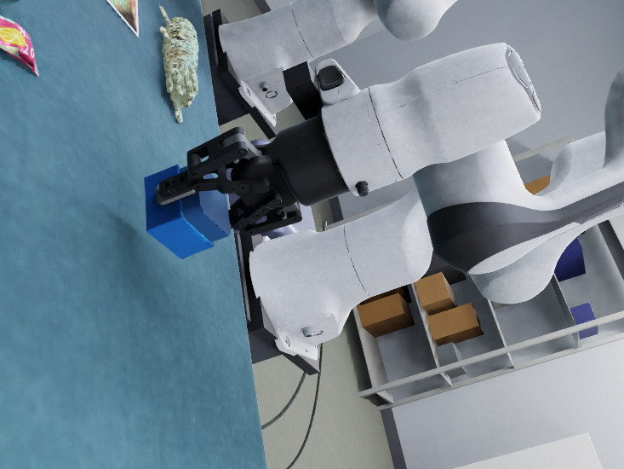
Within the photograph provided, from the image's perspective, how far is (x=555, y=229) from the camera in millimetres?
626

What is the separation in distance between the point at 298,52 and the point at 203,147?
671 millimetres

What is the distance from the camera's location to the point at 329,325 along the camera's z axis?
98.5cm

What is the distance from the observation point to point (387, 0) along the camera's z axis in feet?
3.639

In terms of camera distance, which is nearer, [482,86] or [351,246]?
[482,86]

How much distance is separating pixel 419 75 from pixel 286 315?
46.0cm

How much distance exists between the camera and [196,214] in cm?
61.2

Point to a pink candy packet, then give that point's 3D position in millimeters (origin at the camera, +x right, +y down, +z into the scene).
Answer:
(24, 53), at (-253, -159, 589)

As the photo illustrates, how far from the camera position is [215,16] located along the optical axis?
1261mm

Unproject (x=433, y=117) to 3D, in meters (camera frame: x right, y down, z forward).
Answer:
(0.100, -0.096, 0.553)

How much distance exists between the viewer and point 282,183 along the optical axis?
62.5 cm

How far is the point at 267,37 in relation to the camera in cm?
119.7

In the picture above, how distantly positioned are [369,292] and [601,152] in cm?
35.0

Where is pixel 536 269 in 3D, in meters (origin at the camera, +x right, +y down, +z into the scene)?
(0.277, 0.042, 0.833)

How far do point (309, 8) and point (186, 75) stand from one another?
0.378m

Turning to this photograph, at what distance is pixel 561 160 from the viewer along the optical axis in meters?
0.870

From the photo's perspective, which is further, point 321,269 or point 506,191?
point 321,269

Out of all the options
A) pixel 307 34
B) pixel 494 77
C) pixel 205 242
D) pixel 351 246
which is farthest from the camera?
pixel 307 34
